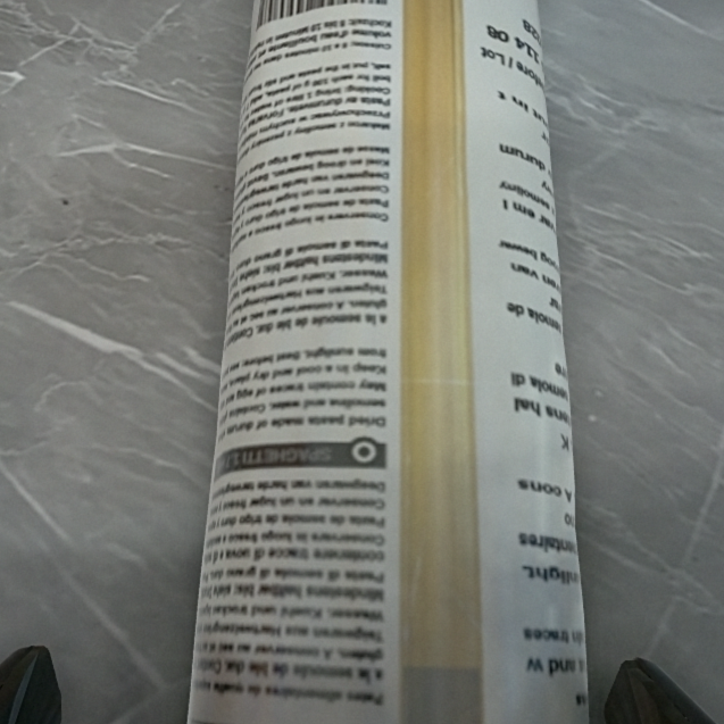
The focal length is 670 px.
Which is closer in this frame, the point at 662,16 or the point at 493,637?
the point at 493,637

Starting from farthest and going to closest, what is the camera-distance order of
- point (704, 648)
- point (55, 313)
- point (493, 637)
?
point (55, 313) → point (704, 648) → point (493, 637)

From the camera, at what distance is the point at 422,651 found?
9.1 cm

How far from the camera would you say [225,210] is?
0.160m

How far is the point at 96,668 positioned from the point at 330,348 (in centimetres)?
7.3

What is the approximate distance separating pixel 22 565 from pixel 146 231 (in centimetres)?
7.7

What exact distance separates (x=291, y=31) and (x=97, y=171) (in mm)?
59

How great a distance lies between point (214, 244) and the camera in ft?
0.513

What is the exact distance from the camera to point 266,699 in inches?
3.54

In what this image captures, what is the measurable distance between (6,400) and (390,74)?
0.102 m

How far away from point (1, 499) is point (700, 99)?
19.3 cm

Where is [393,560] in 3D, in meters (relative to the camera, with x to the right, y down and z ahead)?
(0.004, 0.029, 0.096)

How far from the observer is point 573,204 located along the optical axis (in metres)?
0.165

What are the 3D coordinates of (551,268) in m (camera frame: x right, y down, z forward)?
(0.035, -0.017, 0.127)

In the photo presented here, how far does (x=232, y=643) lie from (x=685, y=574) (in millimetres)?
89

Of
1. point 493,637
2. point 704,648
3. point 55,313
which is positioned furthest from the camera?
point 55,313

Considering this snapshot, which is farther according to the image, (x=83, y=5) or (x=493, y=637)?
(x=83, y=5)

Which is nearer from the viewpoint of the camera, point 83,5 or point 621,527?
point 621,527

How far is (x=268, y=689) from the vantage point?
0.090m

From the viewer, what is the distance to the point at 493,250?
12.0 cm

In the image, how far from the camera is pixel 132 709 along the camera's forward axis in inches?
4.62

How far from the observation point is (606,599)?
12.8 centimetres

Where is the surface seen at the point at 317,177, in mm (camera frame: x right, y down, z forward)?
(-8, -33, 123)
